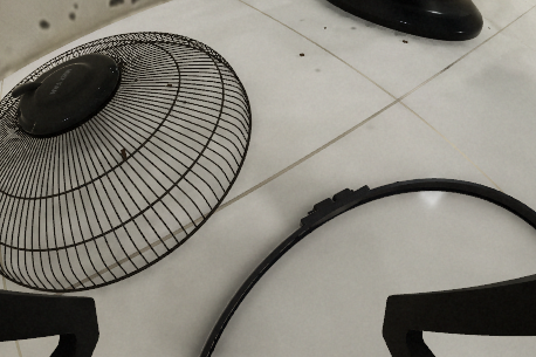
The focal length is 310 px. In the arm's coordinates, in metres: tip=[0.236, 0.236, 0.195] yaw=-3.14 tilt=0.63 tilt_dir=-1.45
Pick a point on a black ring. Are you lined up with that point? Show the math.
Black ring: at (453, 186)
Where the gripper would land if lowered straight down: (252, 346)
Gap right in the image ~ 0.163 m
Gap up in the image ~ 0.096 m
Image right, in the arm's axes = (cos(yaw), sin(yaw)) = (cos(-3.14), sin(-3.14)) = (-1.000, -0.002)
Image up, in the arm's axes = (-sin(yaw), cos(yaw)) = (0.002, -1.000)
Move = gap right * image right + gap up * image up = 0.163 * (-1.000, -0.002) + 0.096 * (0.002, -1.000) = (-0.163, -0.096) m
Goal = tip + move = (0.236, 0.236) + (-0.163, -0.096) = (0.073, 0.140) m
Length of the move = sqrt((-0.163)**2 + (-0.096)**2) = 0.189 m
Lined up (within 0.02 m)? 0.189 >= 0.02, so no
